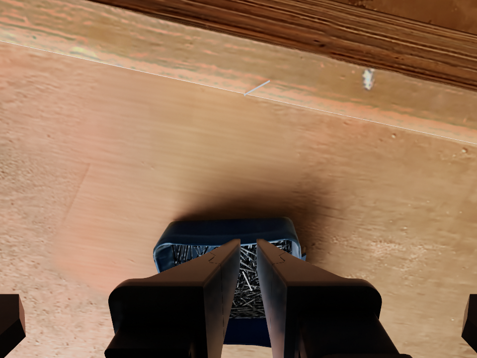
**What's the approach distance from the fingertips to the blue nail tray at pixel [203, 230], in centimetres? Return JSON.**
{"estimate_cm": 3.3}

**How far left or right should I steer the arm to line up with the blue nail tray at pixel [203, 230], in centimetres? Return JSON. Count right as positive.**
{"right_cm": -3.5}

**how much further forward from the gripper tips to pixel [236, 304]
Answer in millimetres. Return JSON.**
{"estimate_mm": 45}

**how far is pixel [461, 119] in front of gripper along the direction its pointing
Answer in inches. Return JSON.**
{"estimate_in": 1.8}

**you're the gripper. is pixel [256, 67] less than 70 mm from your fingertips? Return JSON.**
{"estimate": false}

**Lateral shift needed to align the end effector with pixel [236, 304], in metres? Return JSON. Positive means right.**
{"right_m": -0.012}

